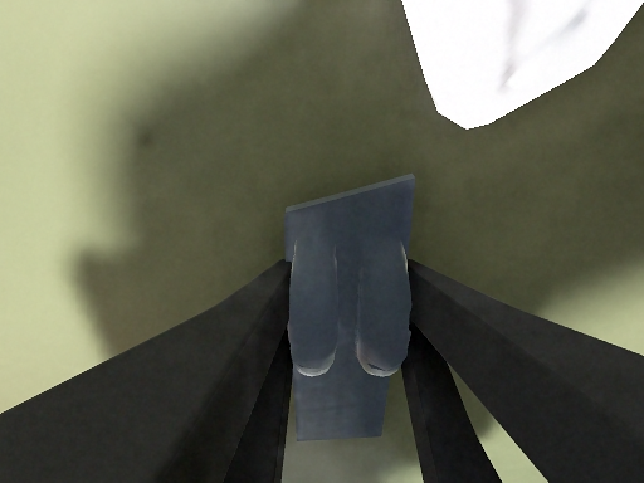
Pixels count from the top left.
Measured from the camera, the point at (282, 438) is 6.2 centimeters away.
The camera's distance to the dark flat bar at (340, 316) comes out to 8.0 centimeters.
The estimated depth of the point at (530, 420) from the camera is 3.1 centimeters.
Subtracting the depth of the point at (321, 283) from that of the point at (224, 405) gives -3.5 centimeters.
